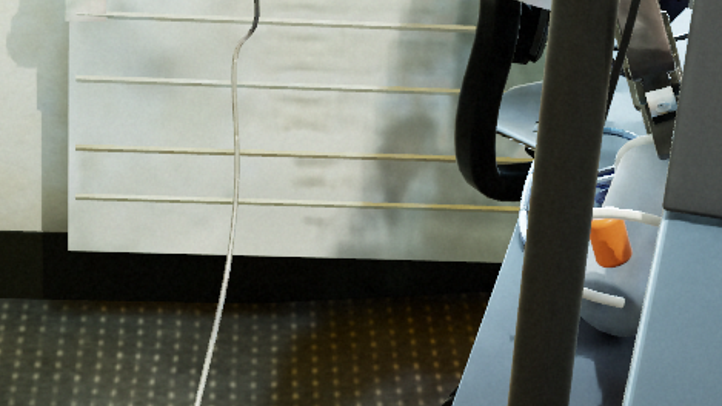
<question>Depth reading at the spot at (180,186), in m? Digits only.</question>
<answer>2.45</answer>
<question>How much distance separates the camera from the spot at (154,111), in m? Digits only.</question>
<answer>2.40</answer>
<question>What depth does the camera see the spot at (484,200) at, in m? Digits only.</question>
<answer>2.48</answer>
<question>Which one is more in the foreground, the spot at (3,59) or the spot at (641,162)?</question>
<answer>spot at (641,162)</answer>
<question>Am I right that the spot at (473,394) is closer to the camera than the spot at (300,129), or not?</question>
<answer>Yes.</answer>
